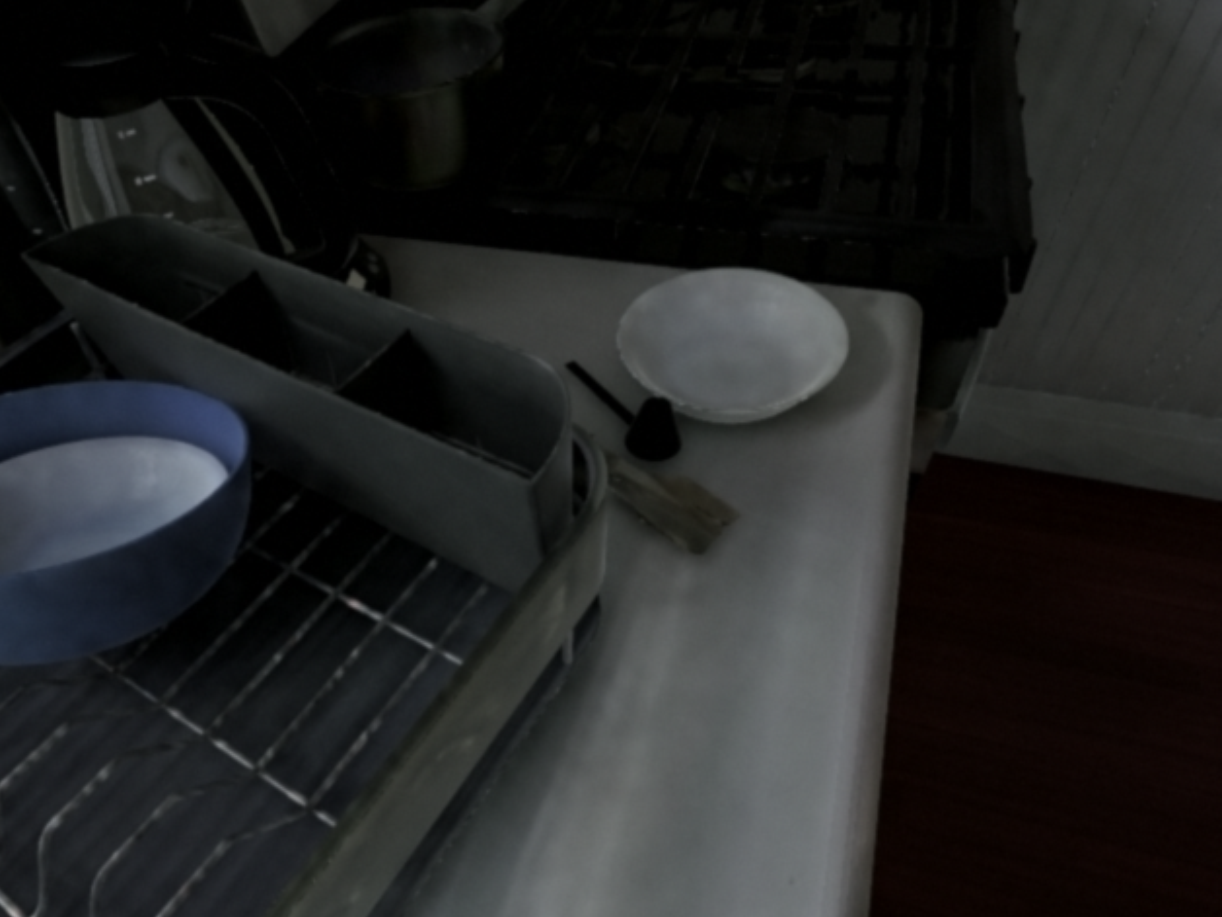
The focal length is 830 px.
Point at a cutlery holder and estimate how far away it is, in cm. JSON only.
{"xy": [429, 372], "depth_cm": 37.7}
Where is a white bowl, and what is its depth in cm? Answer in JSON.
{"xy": [711, 318], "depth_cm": 55.6}
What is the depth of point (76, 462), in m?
0.421
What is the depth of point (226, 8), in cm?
59.1
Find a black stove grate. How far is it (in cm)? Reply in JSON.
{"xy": [999, 92], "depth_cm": 66.1}
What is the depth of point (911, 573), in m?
1.503
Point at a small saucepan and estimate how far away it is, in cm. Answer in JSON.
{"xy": [413, 69], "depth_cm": 69.2}
